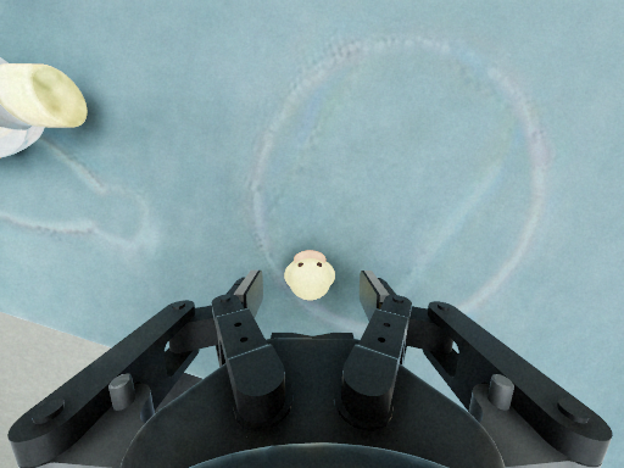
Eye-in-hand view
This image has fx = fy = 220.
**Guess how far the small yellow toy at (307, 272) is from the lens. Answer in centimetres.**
about 14.6 centimetres

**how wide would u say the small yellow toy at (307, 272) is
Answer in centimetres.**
about 3.2 centimetres

